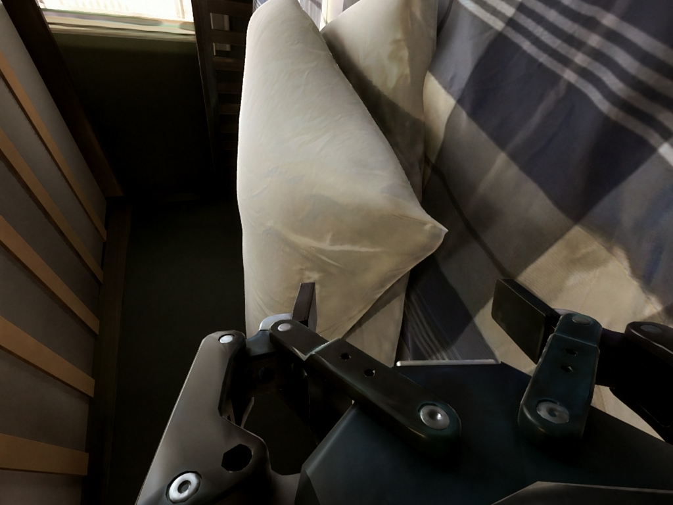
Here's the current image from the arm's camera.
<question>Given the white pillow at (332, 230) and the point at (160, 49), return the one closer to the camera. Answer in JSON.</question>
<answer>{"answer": "white pillow at (332, 230)"}</answer>
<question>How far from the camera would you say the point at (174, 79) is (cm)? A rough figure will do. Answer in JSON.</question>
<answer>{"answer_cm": 138}</answer>
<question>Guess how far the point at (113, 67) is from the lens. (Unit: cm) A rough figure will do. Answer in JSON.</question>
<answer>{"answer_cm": 128}</answer>
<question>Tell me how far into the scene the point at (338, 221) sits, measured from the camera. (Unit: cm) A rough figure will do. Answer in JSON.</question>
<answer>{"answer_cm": 30}</answer>
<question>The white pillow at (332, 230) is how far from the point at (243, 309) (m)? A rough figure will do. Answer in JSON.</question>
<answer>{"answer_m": 1.30}</answer>
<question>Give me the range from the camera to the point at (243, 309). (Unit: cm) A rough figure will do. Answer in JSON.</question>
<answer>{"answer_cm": 150}</answer>
